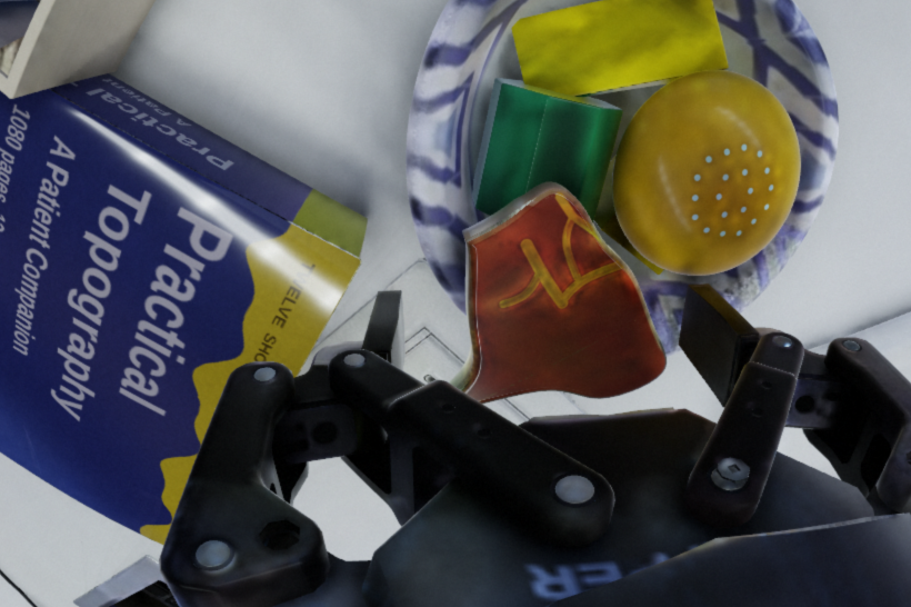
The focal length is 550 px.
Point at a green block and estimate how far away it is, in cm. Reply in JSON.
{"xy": [552, 146], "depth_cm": 15.0}
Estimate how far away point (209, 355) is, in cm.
16.9
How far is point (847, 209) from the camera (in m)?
0.208
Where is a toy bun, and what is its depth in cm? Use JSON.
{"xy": [732, 150], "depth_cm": 14.2}
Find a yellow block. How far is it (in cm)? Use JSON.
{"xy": [658, 42], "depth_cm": 15.2}
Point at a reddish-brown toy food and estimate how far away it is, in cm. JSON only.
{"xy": [569, 322], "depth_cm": 16.1}
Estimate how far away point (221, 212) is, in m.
0.152
